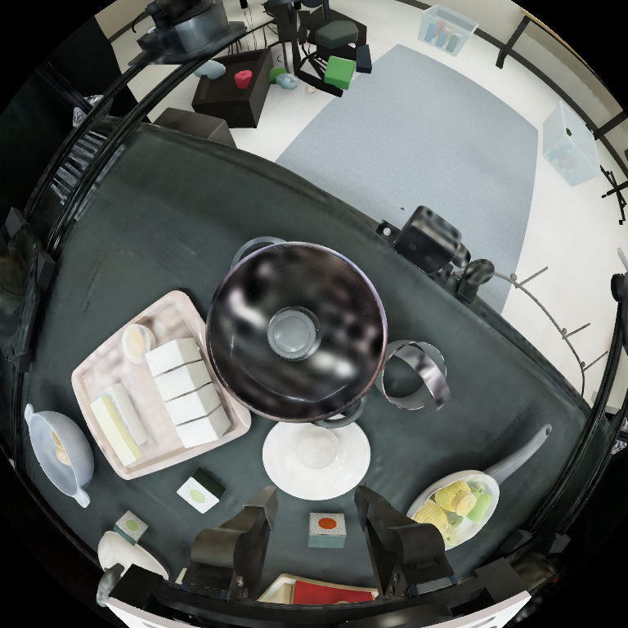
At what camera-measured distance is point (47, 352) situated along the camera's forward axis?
224 millimetres

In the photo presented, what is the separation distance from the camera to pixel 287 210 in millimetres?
230

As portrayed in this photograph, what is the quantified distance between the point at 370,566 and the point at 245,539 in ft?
0.927

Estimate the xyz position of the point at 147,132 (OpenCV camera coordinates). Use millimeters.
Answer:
(-231, -252, 238)

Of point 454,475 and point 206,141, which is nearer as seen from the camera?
point 454,475

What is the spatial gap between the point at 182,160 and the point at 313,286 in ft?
0.778

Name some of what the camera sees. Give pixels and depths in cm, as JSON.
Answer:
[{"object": "yellow block", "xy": [125, 448], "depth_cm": 18.3}, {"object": "dark pot lid", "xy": [282, 343], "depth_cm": 13.6}, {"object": "white sushi slice", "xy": [172, 383], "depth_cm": 18.3}, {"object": "grey biscuit cutter", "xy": [438, 387], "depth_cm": 14.8}, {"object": "light blue container", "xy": [68, 429], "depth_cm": 18.5}]

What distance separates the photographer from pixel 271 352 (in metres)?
0.151

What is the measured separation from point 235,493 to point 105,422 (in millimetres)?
156

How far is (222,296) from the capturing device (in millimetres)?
157

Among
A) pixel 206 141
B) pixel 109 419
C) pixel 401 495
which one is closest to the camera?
pixel 109 419

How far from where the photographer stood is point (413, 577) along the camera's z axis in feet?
0.172

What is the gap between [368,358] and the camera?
0.155 m

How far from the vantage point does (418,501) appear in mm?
192

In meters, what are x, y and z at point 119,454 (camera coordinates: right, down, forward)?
(-0.201, 0.145, 0.182)

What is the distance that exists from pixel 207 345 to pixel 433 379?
0.496 feet

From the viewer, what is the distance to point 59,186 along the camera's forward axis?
239mm

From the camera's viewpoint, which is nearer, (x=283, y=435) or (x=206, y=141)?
(x=283, y=435)
